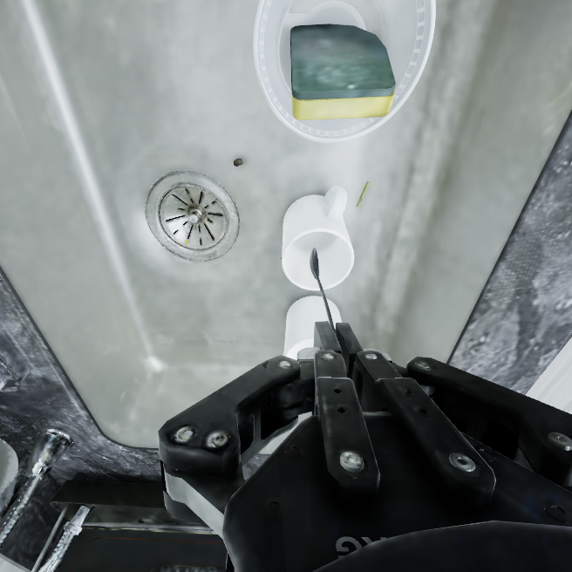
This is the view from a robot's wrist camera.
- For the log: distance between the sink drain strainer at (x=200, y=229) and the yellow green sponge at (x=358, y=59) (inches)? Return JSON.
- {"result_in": 9.8}
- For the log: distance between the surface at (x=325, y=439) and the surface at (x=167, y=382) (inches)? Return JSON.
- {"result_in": 18.7}
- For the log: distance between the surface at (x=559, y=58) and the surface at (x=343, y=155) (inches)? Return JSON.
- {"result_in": 6.6}
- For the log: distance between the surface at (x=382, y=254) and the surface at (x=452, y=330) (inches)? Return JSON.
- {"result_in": 5.2}
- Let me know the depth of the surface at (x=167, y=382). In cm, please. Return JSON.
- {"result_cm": 49.1}
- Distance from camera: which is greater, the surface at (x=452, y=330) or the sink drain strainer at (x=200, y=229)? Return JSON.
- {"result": "sink drain strainer at (x=200, y=229)"}
